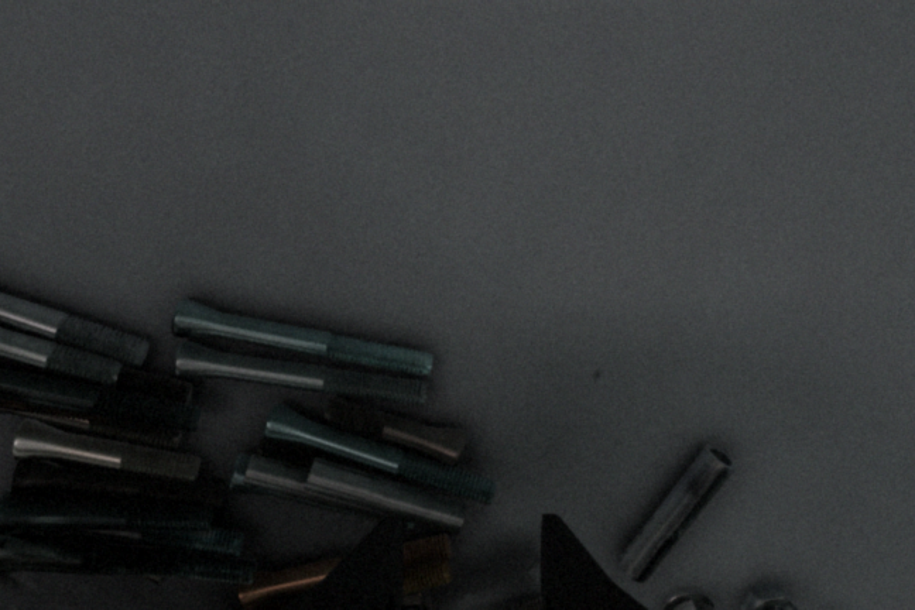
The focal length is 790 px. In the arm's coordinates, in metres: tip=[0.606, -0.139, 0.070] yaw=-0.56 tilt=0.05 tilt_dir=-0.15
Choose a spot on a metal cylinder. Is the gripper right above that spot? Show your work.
Metal cylinder: at (434, 506)
Spot straight below the gripper: (466, 359)
Offset right in the image ≈ -0.010 m
Offset up in the image ≈ -0.036 m
Image right, in the arm's axes = (cos(yaw), sin(yaw)) = (cos(-0.56), sin(-0.56)) = (0.847, -0.531)
Image up, in the arm's axes = (-sin(yaw), cos(yaw)) = (0.531, 0.847)
Move = offset right × image right + offset up × image up = -0.010 × (0.847, -0.531) + (-0.036) × (0.531, 0.847) = (-0.028, -0.025) m
New position = tip + move = (0.606, -0.139) + (-0.028, -0.025) = (0.578, -0.164) m
Length of the move = √((-0.028)² + (-0.025)²) = 0.038 m
Lined up (within 0.02 m)? 0.038 ≥ 0.02, so no
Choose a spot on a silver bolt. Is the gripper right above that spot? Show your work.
Silver bolt: at (304, 379)
Spot straight below the gripper: (466, 359)
Offset right in the image ≈ -0.043 m
Offset up in the image ≈ -0.001 m
Image right, in the arm's axes = (cos(yaw), sin(yaw)) = (cos(-0.56), sin(-0.56)) = (0.847, -0.531)
Image up, in the arm's axes = (-sin(yaw), cos(yaw)) = (0.531, 0.847)
Move = offset right × image right + offset up × image up = -0.043 × (0.847, -0.531) + (-0.001) × (0.531, 0.847) = (-0.037, 0.022) m
New position = tip + move = (0.606, -0.139) + (-0.037, 0.022) = (0.569, -0.117) m
Length of the move = √((-0.037)² + 0.022²) = 0.043 m
Lined up (within 0.02 m)? 0.043 ≥ 0.02, so no
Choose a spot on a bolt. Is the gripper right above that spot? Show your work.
Bolt: at (103, 558)
Spot straight below the gripper: (466, 359)
Offset right in the image ≈ -0.099 m
Offset up in the image ≈ -0.047 m
Image right, in the arm's axes = (cos(yaw), sin(yaw)) = (cos(-0.56), sin(-0.56)) = (0.847, -0.531)
Image up, in the arm's axes = (-sin(yaw), cos(yaw)) = (0.531, 0.847)
Move = offset right × image right + offset up × image up = -0.099 × (0.847, -0.531) + (-0.047) × (0.531, 0.847) = (-0.109, 0.013) m
New position = tip + move = (0.606, -0.139) + (-0.109, 0.013) = (0.497, -0.126) m
Length of the move = √((-0.109)² + 0.013²) = 0.110 m
Lined up (within 0.02 m)? 0.110 ≥ 0.02, so no
